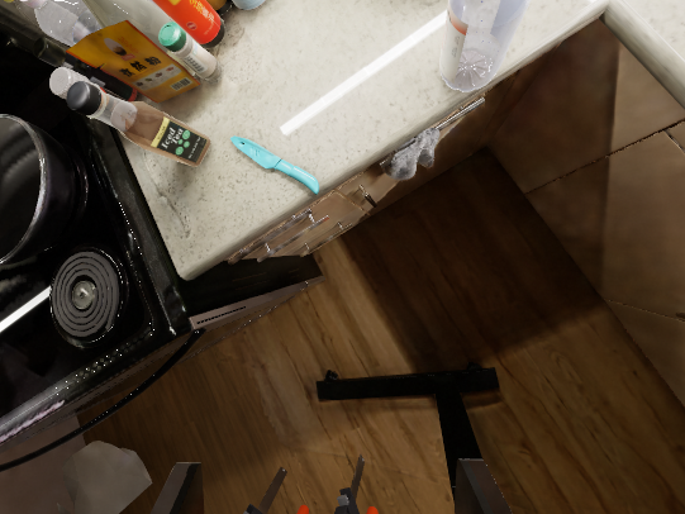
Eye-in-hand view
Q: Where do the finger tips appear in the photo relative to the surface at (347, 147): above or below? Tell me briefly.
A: In the photo, the finger tips are below the surface at (347, 147).
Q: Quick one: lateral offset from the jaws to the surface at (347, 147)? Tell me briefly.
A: 3.6cm right.
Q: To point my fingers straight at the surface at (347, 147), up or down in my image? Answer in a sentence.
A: It's up.
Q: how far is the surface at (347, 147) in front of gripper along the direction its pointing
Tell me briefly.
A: Still 42.4cm.
